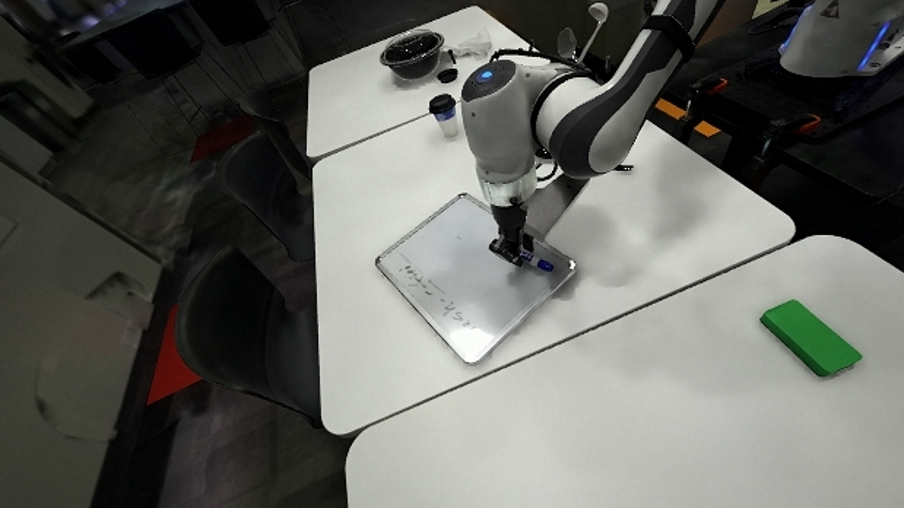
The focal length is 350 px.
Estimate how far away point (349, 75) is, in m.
1.58
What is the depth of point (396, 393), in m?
0.60
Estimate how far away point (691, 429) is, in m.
0.47
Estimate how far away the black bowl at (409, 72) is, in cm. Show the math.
Actual size ≈ 17.8 cm
Edge pixels: (395, 75), (439, 60)
Apparent size = √((439 − 395)² + (75 − 60)²) = 46 px
Distance from the camera = focal length × actual size / apparent size = 350 × 17.8 / 46 = 135.4 cm
